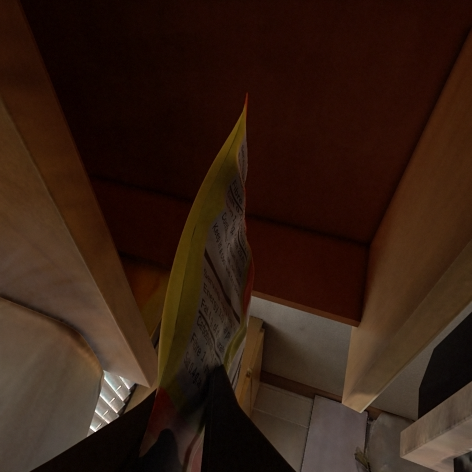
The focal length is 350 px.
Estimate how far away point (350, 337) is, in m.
1.581
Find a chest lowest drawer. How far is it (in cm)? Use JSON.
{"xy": [256, 370], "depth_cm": 177.8}
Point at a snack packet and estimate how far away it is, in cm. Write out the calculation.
Pixel: (217, 270)
Edge pixels: (180, 463), (240, 115)
Size in the image = √((240 - 180)² + (463 - 115)²) = 353 px
Real size ≈ 11.2 cm
Distance = focal length × real size / size in the image = 350 × 11.2 / 353 = 11.1 cm
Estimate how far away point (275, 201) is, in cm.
40.8
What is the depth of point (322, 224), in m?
0.410
